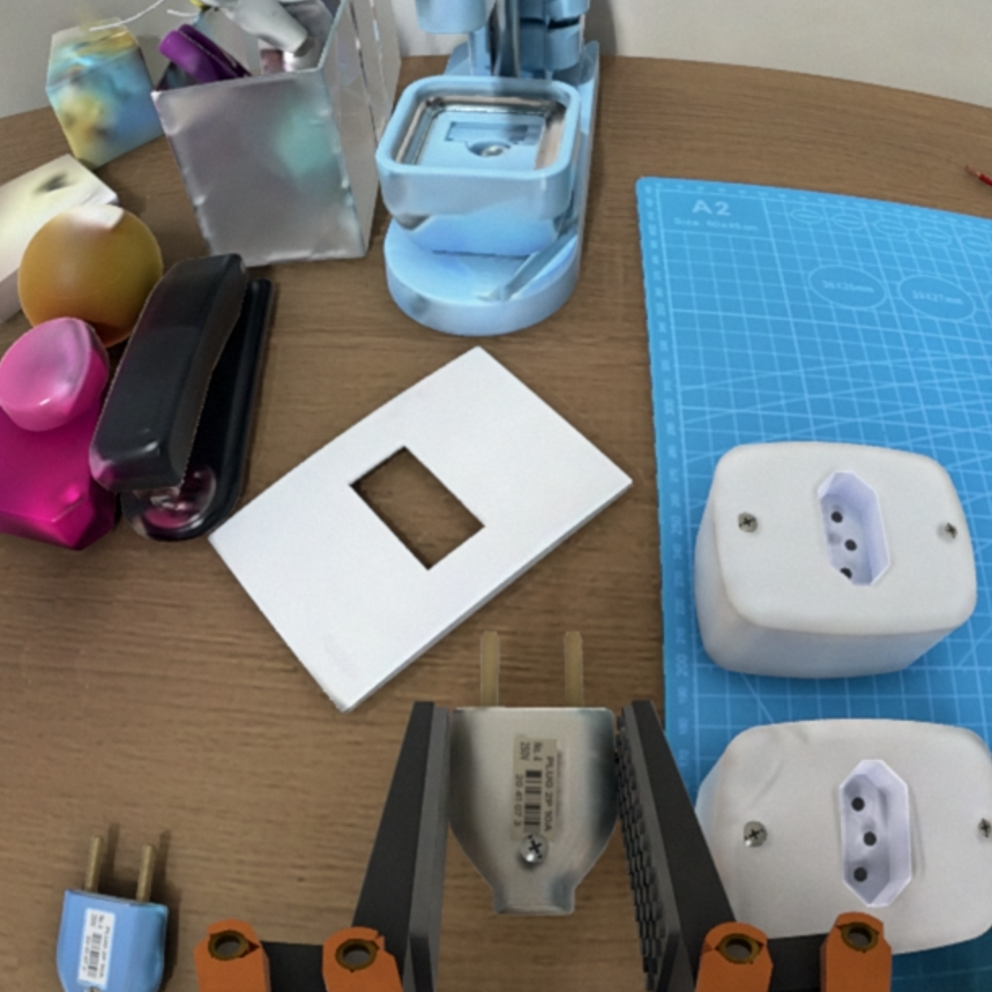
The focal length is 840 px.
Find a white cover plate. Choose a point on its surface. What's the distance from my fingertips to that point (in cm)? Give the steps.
Where the fingertips would meet: at (532, 743), depth ≈ 18.0 cm
White cover plate: at (341, 617), depth ≈ 26.7 cm
Forward = object depth - fingertip depth = 26.7 - 18.0 = 8.7 cm
Right of the fingertips ≈ -5.8 cm
Down from the fingertips ≈ -2.5 cm
Distance = √(forward² + right² + down²) = √(8.7² + (-5.8)² + (-2.5)²) = 10.8 cm
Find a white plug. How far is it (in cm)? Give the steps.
Pixel: (526, 793)
Edges: (449, 772), (615, 774)
Size in pixels = √((615 - 449)² + (774 - 772)²) = 166 px
Real size ≈ 3.5 cm
Distance = focal length × real size / size in pixels = 840 × 3.5 / 166 = 17.7 cm
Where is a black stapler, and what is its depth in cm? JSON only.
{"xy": [187, 400], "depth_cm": 26.3}
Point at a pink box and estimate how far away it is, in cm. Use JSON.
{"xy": [30, 414], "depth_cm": 27.2}
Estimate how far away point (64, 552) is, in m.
0.29
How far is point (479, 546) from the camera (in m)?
0.27
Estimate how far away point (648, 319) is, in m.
0.32
